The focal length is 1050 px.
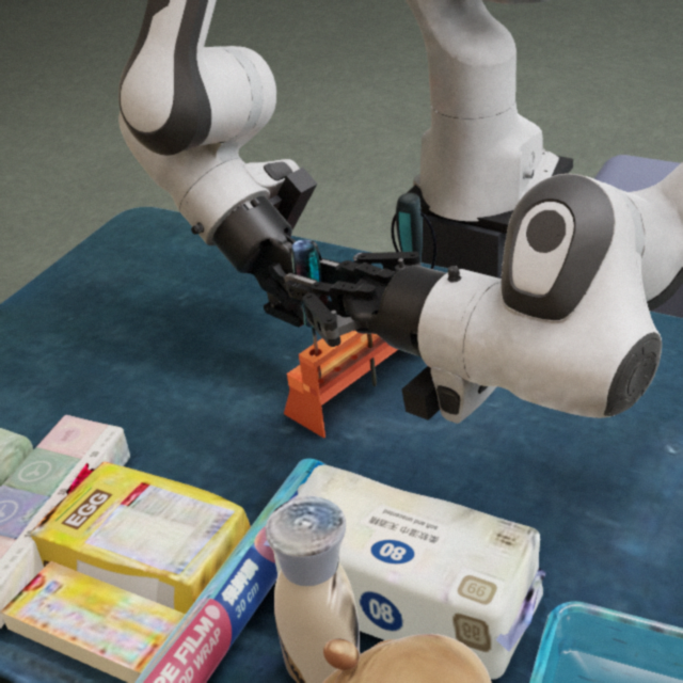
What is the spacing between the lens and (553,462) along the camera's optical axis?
102.7 cm

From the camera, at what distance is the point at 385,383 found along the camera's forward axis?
1.147m

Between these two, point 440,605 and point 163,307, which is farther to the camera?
point 163,307

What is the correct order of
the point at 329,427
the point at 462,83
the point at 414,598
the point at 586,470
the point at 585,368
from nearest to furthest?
the point at 585,368 → the point at 414,598 → the point at 586,470 → the point at 329,427 → the point at 462,83

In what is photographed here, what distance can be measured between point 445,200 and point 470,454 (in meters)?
0.461

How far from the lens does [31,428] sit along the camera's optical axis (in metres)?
1.140

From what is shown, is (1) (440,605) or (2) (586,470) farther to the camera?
(2) (586,470)

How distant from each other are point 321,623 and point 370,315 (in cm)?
26.1

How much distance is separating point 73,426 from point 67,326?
0.841ft

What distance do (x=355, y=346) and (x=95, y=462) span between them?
29.0 cm

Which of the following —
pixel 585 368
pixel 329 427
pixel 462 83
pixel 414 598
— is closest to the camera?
pixel 585 368

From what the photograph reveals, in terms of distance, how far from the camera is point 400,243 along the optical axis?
1.081m

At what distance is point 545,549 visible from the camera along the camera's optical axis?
0.940 metres

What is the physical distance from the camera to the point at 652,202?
0.850 metres

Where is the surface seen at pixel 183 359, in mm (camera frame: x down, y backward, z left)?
(20, -1216, 184)

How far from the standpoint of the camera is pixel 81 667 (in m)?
0.882

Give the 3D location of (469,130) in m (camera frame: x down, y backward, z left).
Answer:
(-0.268, -1.330, -0.162)

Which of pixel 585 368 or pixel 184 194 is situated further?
pixel 184 194

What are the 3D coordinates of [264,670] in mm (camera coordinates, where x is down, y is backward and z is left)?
(272, -863, 64)

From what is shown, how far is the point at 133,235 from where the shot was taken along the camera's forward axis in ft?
4.775

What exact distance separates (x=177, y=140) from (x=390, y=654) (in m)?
0.545

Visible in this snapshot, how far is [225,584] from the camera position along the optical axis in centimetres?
88.0

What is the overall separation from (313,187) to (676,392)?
440mm
